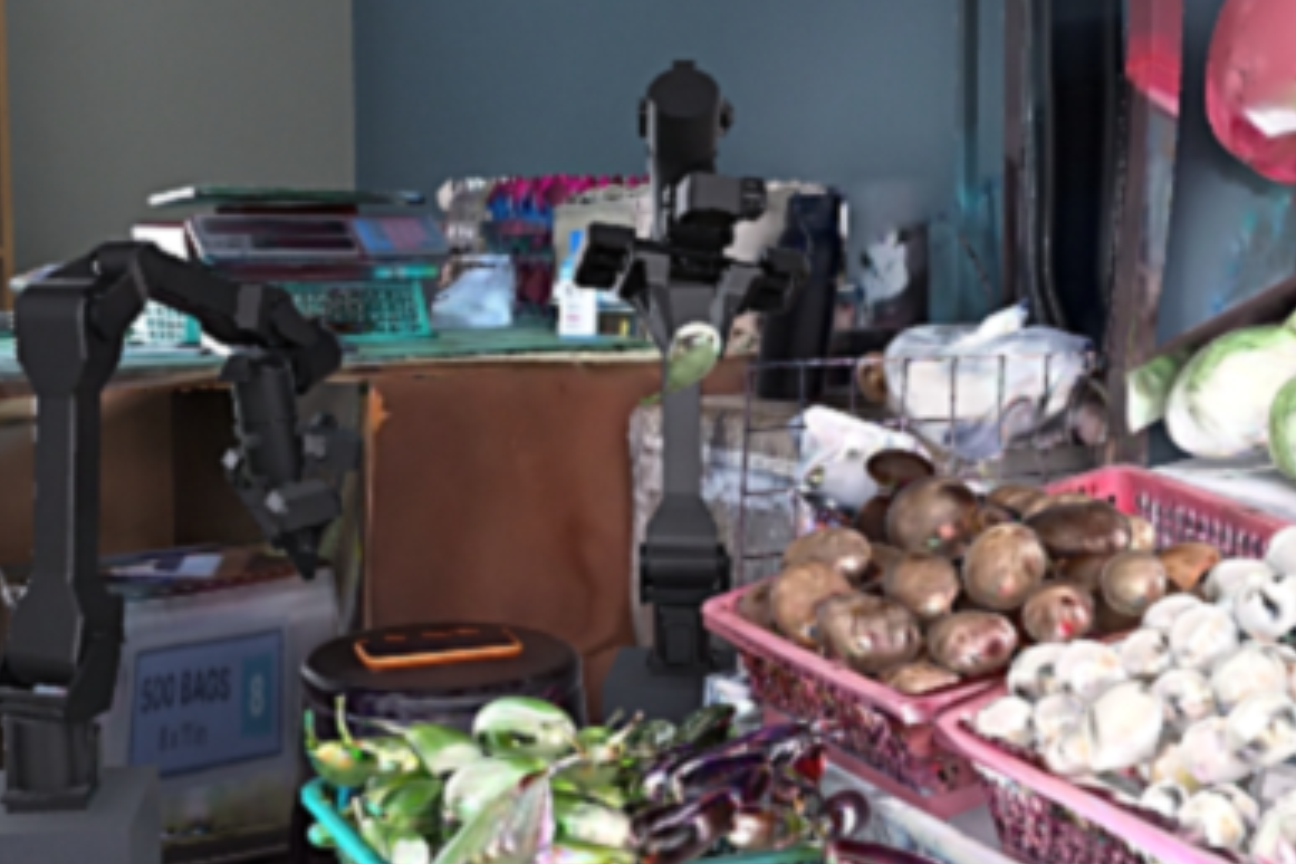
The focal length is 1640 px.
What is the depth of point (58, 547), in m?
1.275
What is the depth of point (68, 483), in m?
1.271
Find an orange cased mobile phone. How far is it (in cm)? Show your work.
Pixel: (426, 648)
Opposite edges: (358, 655), (518, 640)
Size in pixels = sqrt((518 - 358)^2 + (655 - 640)^2) = 161 px
Actual size ≈ 17.0 cm
Depth = focal length * actual size / size in pixels = 1640 * 17.0 / 161 = 173.2 cm
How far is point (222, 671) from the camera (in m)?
1.938
